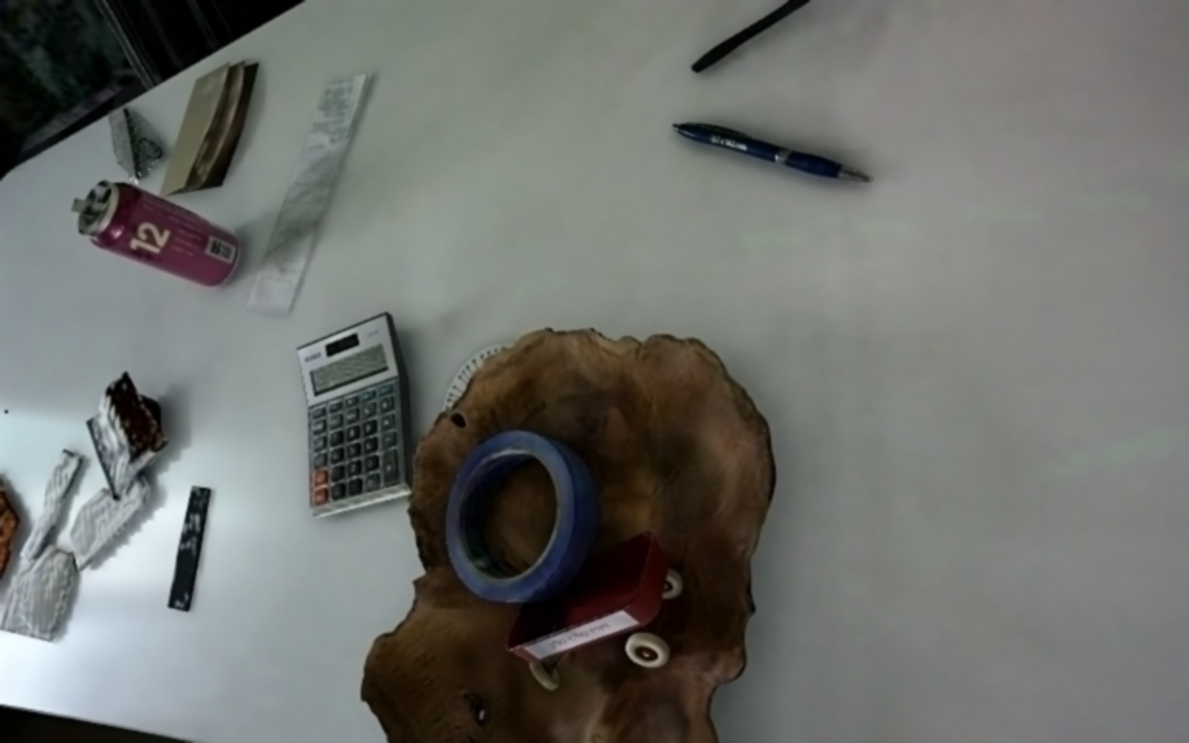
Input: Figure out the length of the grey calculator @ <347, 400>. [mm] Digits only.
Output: 143
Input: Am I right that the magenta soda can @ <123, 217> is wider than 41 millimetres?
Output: yes
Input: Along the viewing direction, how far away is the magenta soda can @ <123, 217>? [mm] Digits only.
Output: 585
